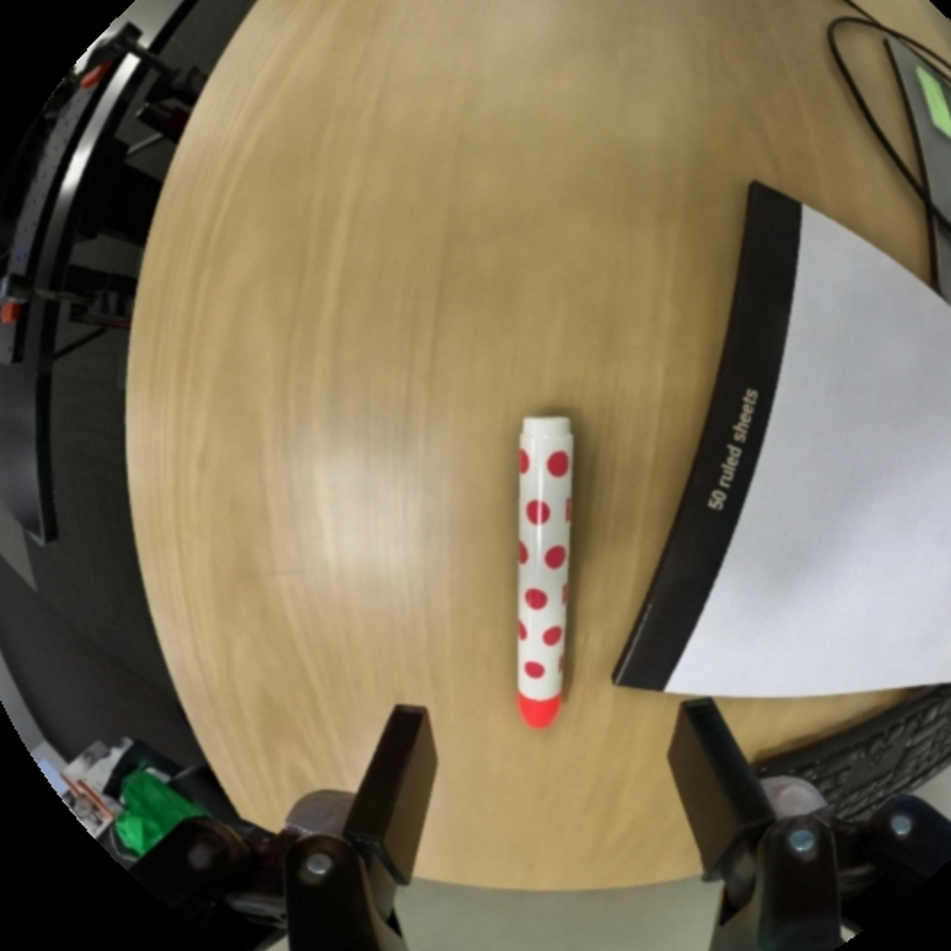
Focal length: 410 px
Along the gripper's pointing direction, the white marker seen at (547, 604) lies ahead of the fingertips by 5.1 cm.
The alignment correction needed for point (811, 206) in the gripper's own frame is 11.9 cm right and 16.2 cm up.
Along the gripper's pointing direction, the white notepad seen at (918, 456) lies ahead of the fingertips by 6.0 cm.
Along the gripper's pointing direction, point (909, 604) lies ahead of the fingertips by 5.8 cm.
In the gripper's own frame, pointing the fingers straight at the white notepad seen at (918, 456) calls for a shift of 17.8 cm right and 5.2 cm up.
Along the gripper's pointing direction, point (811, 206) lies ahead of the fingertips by 7.1 cm.
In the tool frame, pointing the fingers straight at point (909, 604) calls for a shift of 19.8 cm right and 2.9 cm down.
